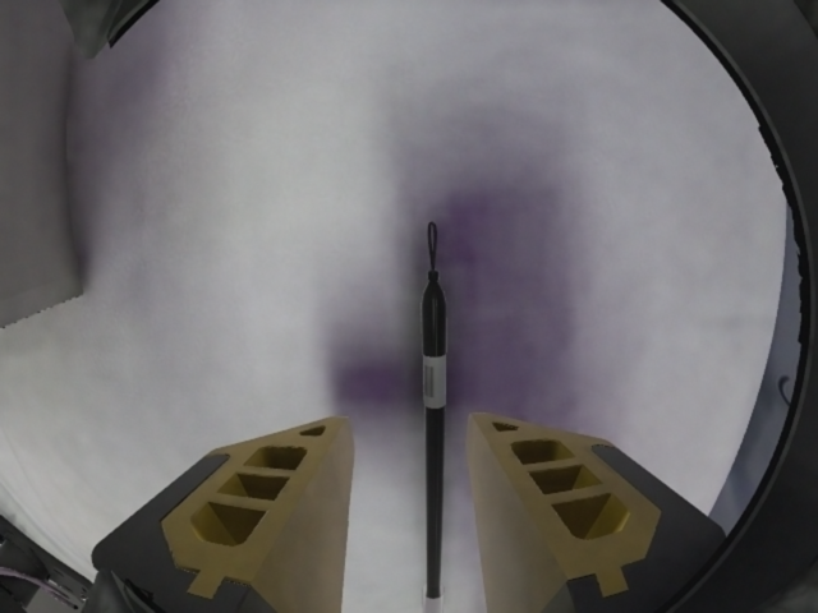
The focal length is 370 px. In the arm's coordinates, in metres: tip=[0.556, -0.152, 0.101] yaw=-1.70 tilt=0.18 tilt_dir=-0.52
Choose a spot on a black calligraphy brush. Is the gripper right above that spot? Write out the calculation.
Black calligraphy brush: at (433, 514)
Going straight down, the gripper lands at: (400, 360)
Offset right in the picture ≈ 0.012 m
Offset up in the picture ≈ -0.076 m
Picture right, in the arm's axes = (cos(yaw), sin(yaw)) = (cos(-1.70), sin(-1.70)) = (-0.129, -0.992)
Picture up, in the arm's axes = (-sin(yaw), cos(yaw)) = (0.992, -0.129)
Move = offset right × picture right + offset up × picture up = 0.012 × (-0.129, -0.992) + (-0.076) × (0.992, -0.129) = (-0.077, -0.002) m
New position = tip + move = (0.556, -0.152) + (-0.077, -0.002) = (0.479, -0.154) m
Distance to move = √((-0.077)² + (-0.002)²) = 0.077 m
Lined up (within 0.02 m)? 0.077 ≥ 0.02, so no
